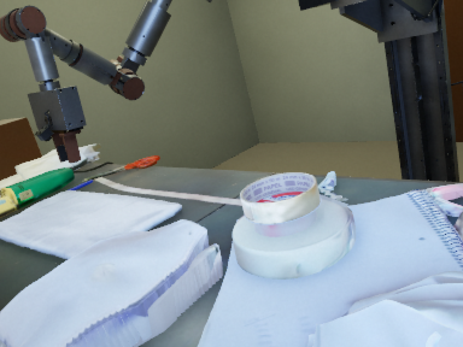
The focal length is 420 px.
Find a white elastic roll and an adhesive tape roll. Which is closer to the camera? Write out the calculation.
White elastic roll: pixel (316, 256), depth: about 39.0 cm
Adhesive tape roll: pixel (247, 198), depth: about 45.8 cm
Depths: 39.0 < 45.8
Answer: white elastic roll
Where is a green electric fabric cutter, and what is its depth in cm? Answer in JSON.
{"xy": [41, 182], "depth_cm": 96.4}
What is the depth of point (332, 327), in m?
0.283
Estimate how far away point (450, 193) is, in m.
0.476
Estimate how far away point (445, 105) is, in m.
1.071
